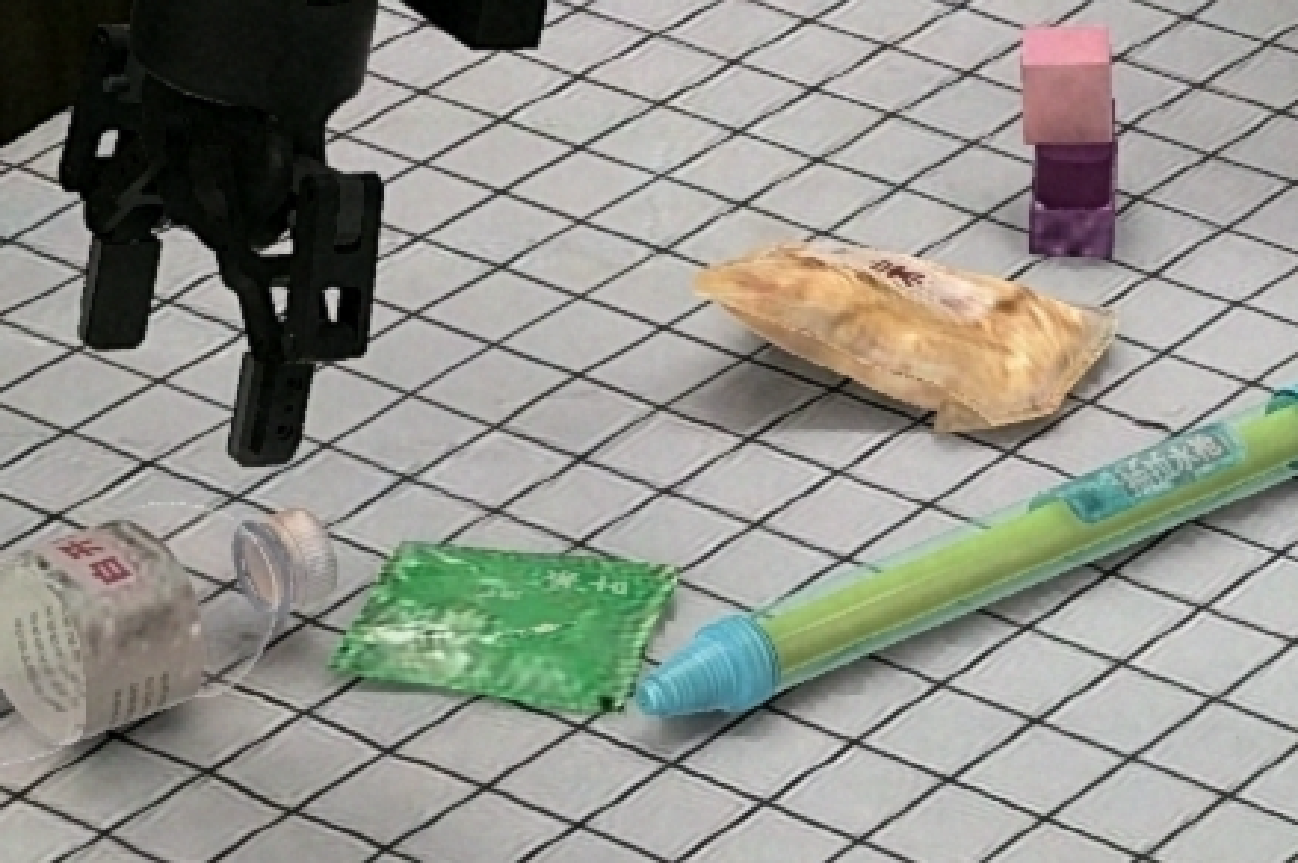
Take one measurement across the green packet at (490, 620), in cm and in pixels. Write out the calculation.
Actual span: about 9.5 cm
Edges: (367, 605), (647, 640)
Span in pixels = sqrt((647 - 367)^2 + (640 - 605)^2) = 282 px
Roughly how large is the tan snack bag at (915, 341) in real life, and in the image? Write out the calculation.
Actual span: about 13.8 cm
Edges: (695, 278), (1072, 386)
Span in pixels = sqrt((1072 - 695)^2 + (386 - 278)^2) = 392 px
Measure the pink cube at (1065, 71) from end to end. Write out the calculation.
Actual span: about 4.4 cm
Edges: (1065, 27), (1065, 144)
Span in pixels = 144 - 27 = 117 px
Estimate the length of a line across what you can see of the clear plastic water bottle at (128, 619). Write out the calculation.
Actual span: about 6.2 cm
Edges: (96, 526), (160, 708)
Span in pixels = sqrt((160 - 96)^2 + (708 - 526)^2) = 193 px
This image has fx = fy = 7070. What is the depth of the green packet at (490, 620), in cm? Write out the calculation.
Depth = focal length * actual span / span in pixels = 7070 * 9.5 / 282 = 238.2 cm
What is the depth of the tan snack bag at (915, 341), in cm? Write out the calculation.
Depth = focal length * actual span / span in pixels = 7070 * 13.8 / 392 = 248.9 cm
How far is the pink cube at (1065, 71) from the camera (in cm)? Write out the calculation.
Depth = focal length * actual span / span in pixels = 7070 * 4.4 / 117 = 265.9 cm
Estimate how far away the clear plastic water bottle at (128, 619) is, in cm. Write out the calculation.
Depth = focal length * actual span / span in pixels = 7070 * 6.2 / 193 = 227.1 cm
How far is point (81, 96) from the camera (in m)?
2.269
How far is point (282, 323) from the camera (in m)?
2.203
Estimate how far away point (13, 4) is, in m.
3.274
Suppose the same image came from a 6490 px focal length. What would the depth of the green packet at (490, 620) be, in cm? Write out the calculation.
Depth = focal length * actual span / span in pixels = 6490 * 9.5 / 282 = 218.6 cm
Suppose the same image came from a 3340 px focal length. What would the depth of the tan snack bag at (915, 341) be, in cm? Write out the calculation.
Depth = focal length * actual span / span in pixels = 3340 * 13.8 / 392 = 117.6 cm
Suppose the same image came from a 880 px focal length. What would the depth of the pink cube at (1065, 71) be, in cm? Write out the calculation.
Depth = focal length * actual span / span in pixels = 880 * 4.4 / 117 = 33.1 cm
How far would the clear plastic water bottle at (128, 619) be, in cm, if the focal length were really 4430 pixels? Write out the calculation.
Depth = focal length * actual span / span in pixels = 4430 * 6.2 / 193 = 142.3 cm
